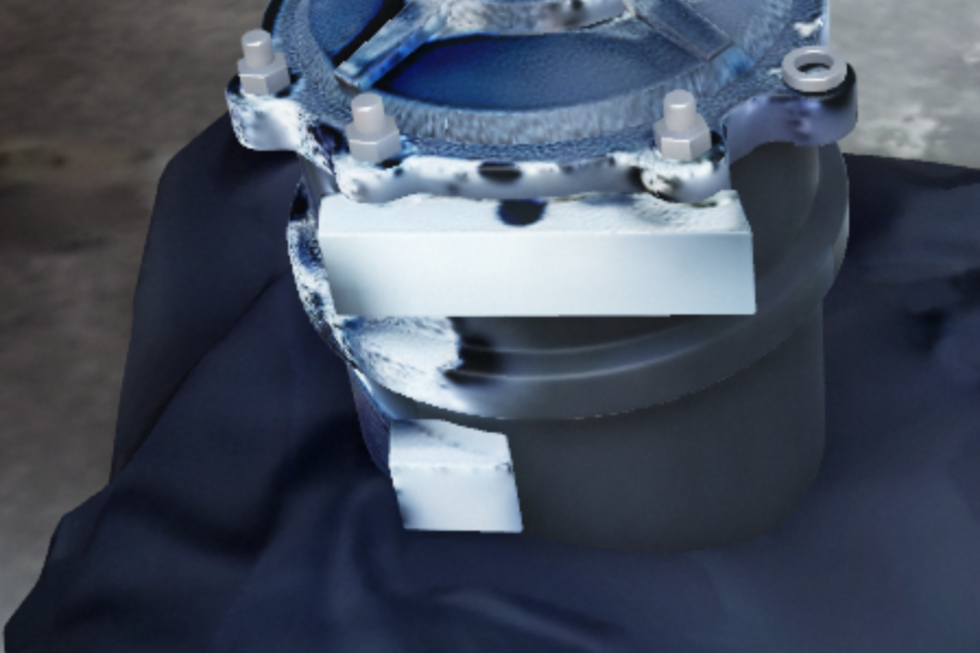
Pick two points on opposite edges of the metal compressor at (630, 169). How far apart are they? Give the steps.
Real span: about 15.5 cm
Edges: (233, 129), (848, 192)
Apparent span = sqrt((848 - 233)^2 + (192 - 129)^2) = 618 px
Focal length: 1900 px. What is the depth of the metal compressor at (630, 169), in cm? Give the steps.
Distance = focal length * real span / apparent span = 1900 * 15.5 / 618 = 47.7 cm
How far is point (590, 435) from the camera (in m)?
0.461
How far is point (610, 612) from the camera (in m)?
0.463
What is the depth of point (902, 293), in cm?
58.5
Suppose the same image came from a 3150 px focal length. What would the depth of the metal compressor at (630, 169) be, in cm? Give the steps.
Distance = focal length * real span / apparent span = 3150 * 15.5 / 618 = 79.0 cm
